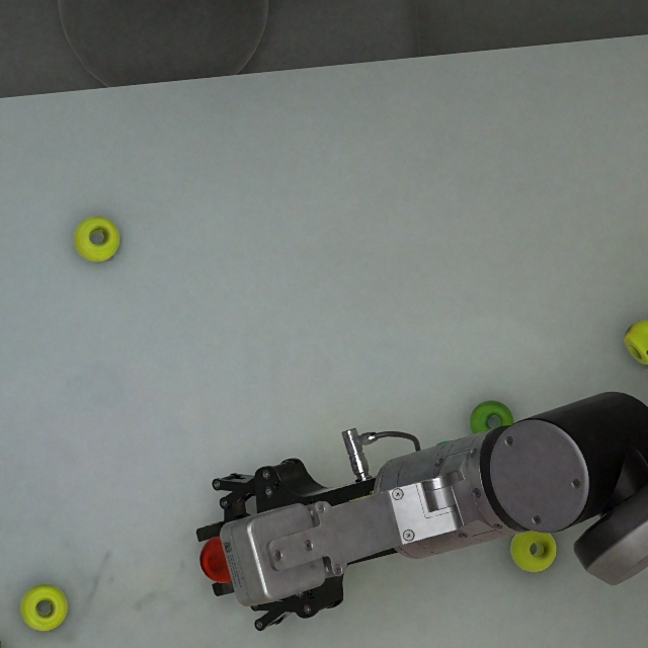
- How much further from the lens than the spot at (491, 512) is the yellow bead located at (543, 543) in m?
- approx. 0.21 metres
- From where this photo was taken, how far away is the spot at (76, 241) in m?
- approx. 1.18 metres
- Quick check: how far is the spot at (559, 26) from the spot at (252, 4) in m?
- approx. 0.54 metres
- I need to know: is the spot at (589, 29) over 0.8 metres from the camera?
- yes
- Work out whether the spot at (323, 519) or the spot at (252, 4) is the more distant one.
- the spot at (252, 4)
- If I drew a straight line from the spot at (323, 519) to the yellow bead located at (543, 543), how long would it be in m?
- approx. 0.29 metres
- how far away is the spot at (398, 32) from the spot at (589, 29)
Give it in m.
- approx. 0.38 metres
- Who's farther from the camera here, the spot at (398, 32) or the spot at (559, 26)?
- the spot at (559, 26)
